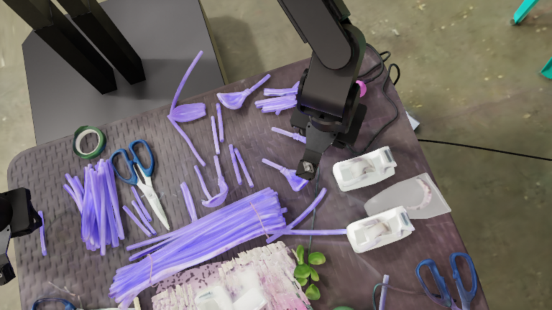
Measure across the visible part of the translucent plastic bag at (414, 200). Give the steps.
Physical size ≈ 12.1 cm
Endpoints: (370, 216), (439, 191)
Size in the image = √((439 - 370)² + (216 - 191)²) = 73 px
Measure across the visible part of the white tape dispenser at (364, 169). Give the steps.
Physical size ≈ 9.9 cm
Endpoints: (336, 179), (394, 160)
Size in the image = √((394 - 336)² + (179 - 160)²) = 61 px
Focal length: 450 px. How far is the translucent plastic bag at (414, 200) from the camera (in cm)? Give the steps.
Distance = focal length · physical size / size in the image = 450 · 12.1 / 73 = 74.6 cm
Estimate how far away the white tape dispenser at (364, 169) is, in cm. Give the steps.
Distance = focal length · physical size / size in the image = 450 · 9.9 / 61 = 73.0 cm
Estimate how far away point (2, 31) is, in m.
1.833
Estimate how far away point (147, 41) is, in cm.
144.7
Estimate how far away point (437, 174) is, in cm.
147.6
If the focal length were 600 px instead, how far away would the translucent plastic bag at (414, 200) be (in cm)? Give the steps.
Distance = focal length · physical size / size in the image = 600 · 12.1 / 73 = 99.5 cm
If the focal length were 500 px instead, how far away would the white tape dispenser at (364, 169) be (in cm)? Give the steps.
Distance = focal length · physical size / size in the image = 500 · 9.9 / 61 = 81.1 cm
